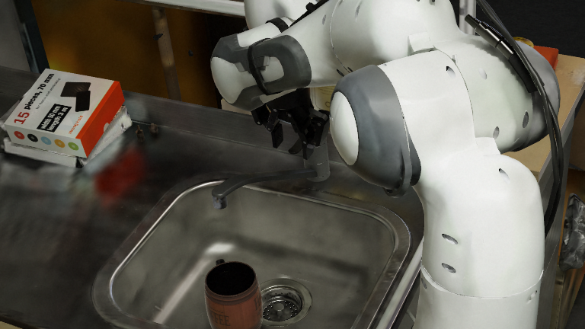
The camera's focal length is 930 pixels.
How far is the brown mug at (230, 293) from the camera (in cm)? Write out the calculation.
Real size: about 9.3 cm
Edges: (205, 293), (261, 293)
Apparent size = 261 - 205 = 56 px
Depth = focal length * real size / apparent size = 930 * 9.3 / 56 = 154.4 cm
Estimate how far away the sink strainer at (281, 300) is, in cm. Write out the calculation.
Real size: about 6.1 cm
Edges: (281, 287), (283, 320)
Apparent size = sqrt((283 - 281)^2 + (320 - 287)^2) = 33 px
Depth = focal length * real size / apparent size = 930 * 6.1 / 33 = 171.9 cm
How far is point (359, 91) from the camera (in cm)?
80.6
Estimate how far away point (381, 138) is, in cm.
79.7
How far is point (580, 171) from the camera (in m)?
2.54
